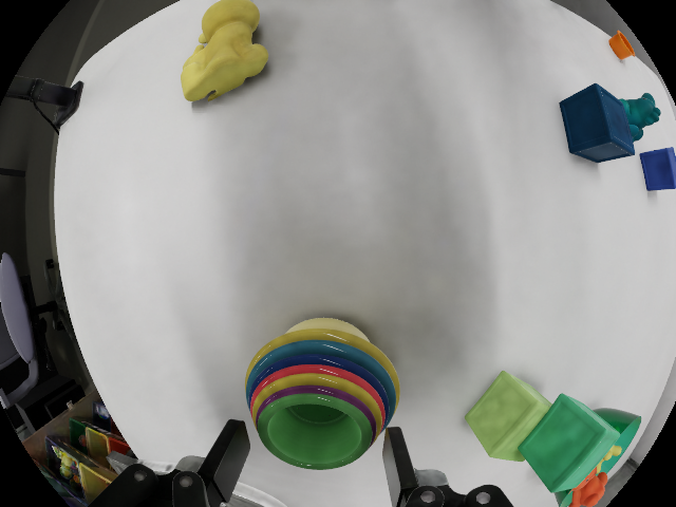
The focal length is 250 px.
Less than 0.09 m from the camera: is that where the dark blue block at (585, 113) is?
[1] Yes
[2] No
[2]
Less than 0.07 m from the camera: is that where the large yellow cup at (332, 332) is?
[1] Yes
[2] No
[2]
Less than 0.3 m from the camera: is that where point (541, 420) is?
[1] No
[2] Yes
[2]
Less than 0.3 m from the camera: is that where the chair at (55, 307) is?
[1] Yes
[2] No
[2]
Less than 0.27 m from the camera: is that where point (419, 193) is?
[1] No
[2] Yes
[2]
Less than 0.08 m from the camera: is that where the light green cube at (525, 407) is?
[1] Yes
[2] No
[2]
